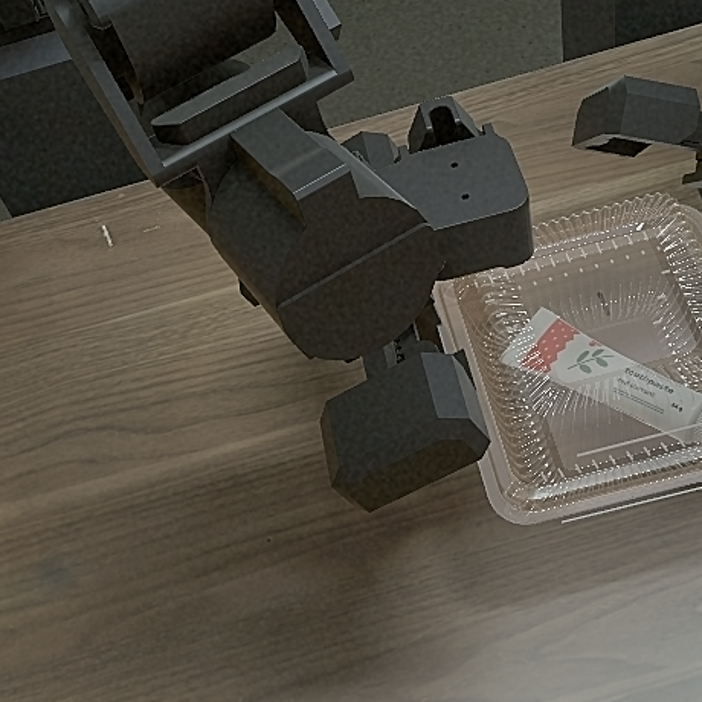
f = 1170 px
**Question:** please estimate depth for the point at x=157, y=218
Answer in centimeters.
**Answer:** Roughly 72.3 cm.

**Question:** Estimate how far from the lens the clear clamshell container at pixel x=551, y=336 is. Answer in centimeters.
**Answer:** 51.0 cm, roughly.

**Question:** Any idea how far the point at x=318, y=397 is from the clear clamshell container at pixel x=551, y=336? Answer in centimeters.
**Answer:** Roughly 15.6 cm in a straight line.

